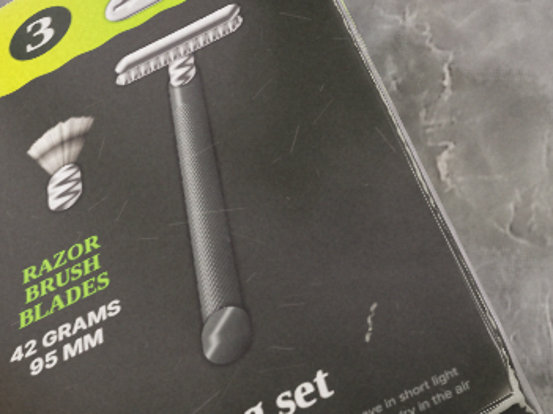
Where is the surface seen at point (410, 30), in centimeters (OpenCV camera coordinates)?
(4.2, -5.5, 25.0)

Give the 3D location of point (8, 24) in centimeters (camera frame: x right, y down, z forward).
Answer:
(-7.8, -5.3, 24.6)

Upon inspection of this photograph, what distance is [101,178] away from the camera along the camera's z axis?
0.189 meters

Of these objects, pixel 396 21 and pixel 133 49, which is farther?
pixel 396 21

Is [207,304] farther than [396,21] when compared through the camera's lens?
No

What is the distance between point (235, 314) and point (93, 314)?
0.032 meters

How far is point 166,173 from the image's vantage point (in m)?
0.181

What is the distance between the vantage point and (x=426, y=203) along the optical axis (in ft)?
0.482

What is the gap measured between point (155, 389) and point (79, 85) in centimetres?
9.4

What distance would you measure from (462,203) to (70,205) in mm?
95

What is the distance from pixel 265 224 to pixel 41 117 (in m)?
0.082

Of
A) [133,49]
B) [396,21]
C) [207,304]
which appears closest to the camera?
[207,304]

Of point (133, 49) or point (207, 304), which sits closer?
point (207, 304)

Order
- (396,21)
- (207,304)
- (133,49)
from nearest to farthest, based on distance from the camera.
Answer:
1. (207,304)
2. (133,49)
3. (396,21)

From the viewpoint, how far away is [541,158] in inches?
8.02

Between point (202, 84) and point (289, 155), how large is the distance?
36 mm

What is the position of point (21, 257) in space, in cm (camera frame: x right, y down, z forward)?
(-5.5, 1.1, 18.6)

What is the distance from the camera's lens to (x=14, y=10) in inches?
9.82

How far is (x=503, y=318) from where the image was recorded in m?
0.185

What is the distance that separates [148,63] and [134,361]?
0.268ft

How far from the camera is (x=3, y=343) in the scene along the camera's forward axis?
0.567ft

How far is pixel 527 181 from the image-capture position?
0.662 feet

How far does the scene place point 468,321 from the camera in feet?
0.427
